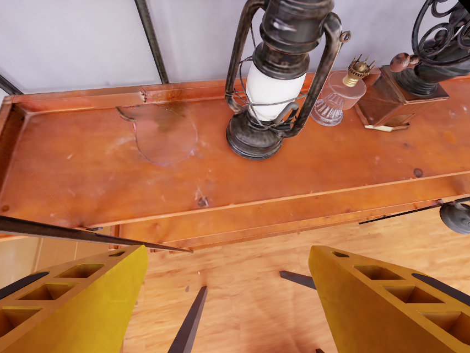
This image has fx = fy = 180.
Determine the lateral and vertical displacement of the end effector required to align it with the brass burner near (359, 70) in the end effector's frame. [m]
0.216 to the right / 0.118 up
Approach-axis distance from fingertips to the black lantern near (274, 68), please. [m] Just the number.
0.167
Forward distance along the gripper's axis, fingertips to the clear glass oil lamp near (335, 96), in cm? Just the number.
28.6
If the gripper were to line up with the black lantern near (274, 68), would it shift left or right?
right
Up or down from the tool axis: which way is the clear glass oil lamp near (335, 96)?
up
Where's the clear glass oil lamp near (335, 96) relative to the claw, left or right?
right
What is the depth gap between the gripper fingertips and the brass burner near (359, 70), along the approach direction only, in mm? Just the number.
271
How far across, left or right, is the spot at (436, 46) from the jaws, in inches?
12.2 to the right
